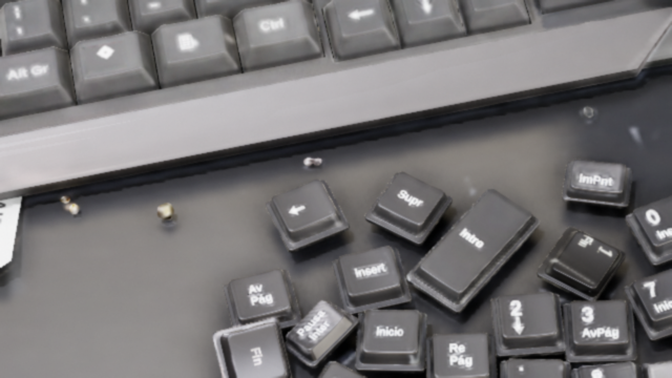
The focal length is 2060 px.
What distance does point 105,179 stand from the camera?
56.7 cm

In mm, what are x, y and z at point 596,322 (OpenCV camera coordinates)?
(67, 34, 528)

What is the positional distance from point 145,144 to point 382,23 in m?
0.074

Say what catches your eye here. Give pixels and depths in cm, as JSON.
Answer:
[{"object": "supr keycap", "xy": [416, 213], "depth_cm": 55.1}, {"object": "pausa keycap", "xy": [320, 322], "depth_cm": 53.3}, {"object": "insert keycap", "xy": [381, 267], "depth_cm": 54.2}, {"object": "intro keycap", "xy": [467, 264], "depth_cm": 54.1}]

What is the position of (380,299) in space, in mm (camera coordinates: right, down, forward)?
(12, 29, 539)

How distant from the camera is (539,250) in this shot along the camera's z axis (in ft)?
1.813

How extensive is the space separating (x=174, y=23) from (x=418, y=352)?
0.397 feet

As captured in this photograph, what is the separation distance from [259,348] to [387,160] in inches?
2.91

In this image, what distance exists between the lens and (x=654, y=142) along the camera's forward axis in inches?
22.45

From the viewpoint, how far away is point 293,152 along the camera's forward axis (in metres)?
0.576

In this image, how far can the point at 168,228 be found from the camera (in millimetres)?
564

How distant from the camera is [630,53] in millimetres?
573

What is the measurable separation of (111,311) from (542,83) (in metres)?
0.134

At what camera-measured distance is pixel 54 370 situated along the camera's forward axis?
1.776 ft

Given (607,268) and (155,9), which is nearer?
(607,268)

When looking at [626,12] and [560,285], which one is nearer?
[560,285]

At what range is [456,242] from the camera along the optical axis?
21.45 inches
